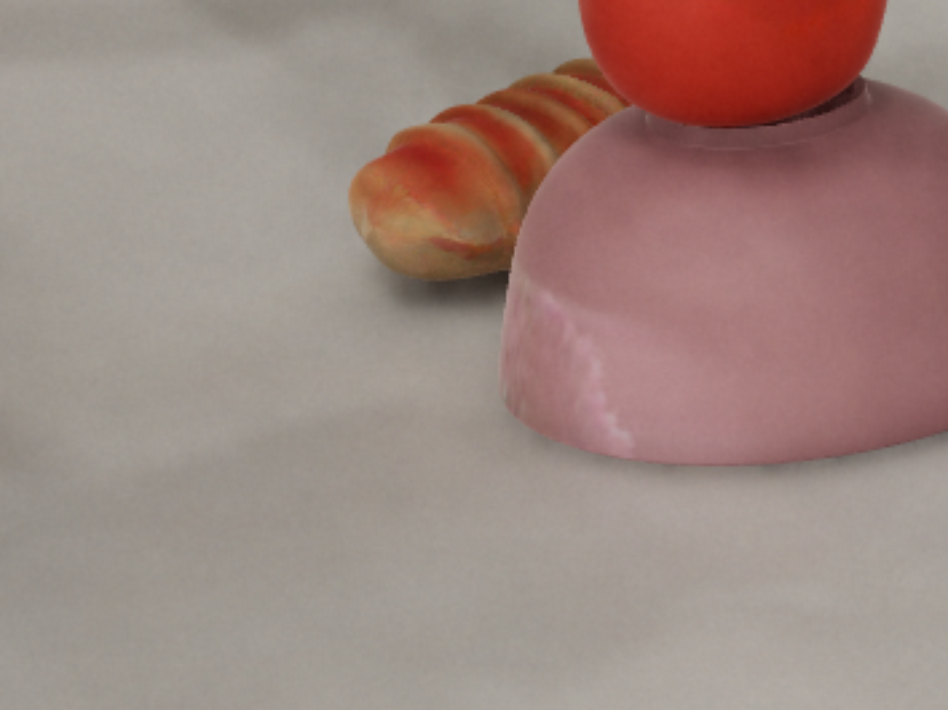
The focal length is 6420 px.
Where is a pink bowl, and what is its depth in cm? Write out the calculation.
Location: (842, 215)
Opposite edges: (752, 126), (795, 460)
Apparent size = √((795 - 752)² + (460 - 126)²) = 337 px
True size ≈ 8.7 cm
Depth = focal length · true size / apparent size = 6420 · 8.7 / 337 = 165.7 cm
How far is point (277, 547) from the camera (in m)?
1.591
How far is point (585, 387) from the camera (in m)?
1.628
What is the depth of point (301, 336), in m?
1.735
